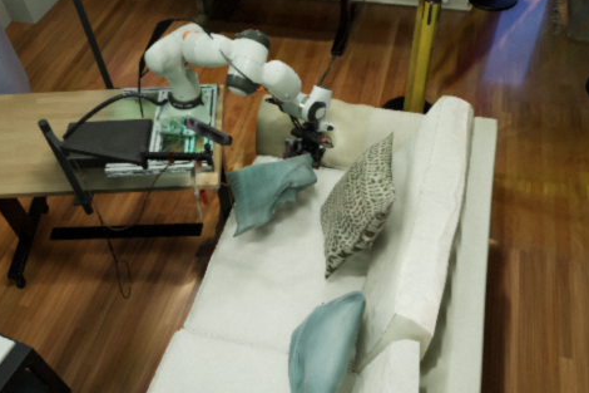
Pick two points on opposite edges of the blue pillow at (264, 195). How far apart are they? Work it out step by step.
True size ≈ 30.7 cm
Edge pixels: (235, 202), (310, 186)
Apparent size = √((310 - 235)² + (202 - 186)²) = 77 px
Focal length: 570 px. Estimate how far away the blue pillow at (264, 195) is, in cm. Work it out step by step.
Depth = focal length × true size / apparent size = 570 × 30.7 / 77 = 227.3 cm
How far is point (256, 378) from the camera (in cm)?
195.3
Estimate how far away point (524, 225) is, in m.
2.902
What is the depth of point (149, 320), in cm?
267.0
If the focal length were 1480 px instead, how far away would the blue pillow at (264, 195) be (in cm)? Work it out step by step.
Depth = focal length × true size / apparent size = 1480 × 30.7 / 77 = 590.1 cm
